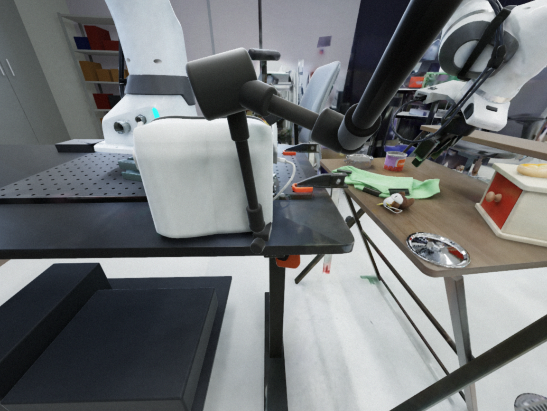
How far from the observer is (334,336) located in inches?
38.34

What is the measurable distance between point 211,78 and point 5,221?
442mm

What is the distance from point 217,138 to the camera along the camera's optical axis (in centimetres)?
26.1

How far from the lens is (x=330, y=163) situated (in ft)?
2.781

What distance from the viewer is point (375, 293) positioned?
1.166m

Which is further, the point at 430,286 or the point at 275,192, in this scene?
the point at 430,286

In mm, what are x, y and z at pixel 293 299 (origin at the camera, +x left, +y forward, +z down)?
(-109, 1148, 483)

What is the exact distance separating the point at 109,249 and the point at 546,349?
1587 millimetres

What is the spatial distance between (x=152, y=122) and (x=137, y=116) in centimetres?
19.1

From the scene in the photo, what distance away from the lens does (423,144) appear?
547mm

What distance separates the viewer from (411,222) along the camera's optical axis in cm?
47.5

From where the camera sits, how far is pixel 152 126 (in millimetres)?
258

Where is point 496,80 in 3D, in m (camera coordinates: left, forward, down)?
(-0.423, 0.411, -0.237)

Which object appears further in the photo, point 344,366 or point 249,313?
point 249,313

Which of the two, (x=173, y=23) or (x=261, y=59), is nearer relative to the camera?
(x=173, y=23)

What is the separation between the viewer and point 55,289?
32.46 inches

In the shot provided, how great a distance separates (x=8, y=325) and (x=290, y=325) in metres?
0.961
